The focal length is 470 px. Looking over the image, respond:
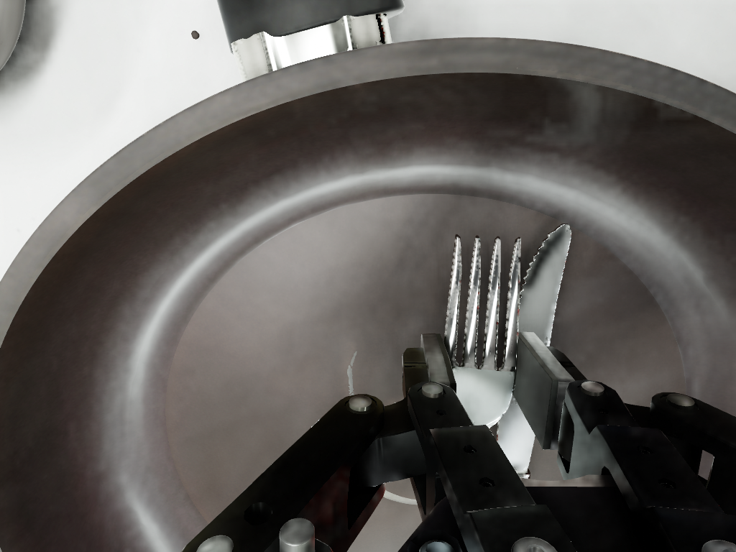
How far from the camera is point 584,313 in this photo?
18.2 cm

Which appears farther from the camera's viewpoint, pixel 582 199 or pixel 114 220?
pixel 582 199

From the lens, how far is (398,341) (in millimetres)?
188

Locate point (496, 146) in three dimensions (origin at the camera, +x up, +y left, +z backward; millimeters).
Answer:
(41, -41, -151)

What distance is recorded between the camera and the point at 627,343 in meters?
0.187

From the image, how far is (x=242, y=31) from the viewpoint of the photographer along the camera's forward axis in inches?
4.40

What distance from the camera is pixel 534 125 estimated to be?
138 millimetres

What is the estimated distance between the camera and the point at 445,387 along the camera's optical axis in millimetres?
122

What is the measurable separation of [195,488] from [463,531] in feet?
0.605

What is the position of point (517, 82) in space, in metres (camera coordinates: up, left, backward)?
(0.045, -0.035, -0.110)

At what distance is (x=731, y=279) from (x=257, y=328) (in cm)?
17.2

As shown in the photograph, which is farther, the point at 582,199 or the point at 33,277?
the point at 582,199

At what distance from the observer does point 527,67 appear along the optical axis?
10.3 cm

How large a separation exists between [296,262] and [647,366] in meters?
0.146

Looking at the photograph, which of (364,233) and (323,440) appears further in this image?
(364,233)

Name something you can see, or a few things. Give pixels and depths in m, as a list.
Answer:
- fork [486,397]: 0.160 m

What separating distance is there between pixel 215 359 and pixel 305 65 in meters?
0.130

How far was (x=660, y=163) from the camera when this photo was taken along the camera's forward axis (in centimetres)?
13.8
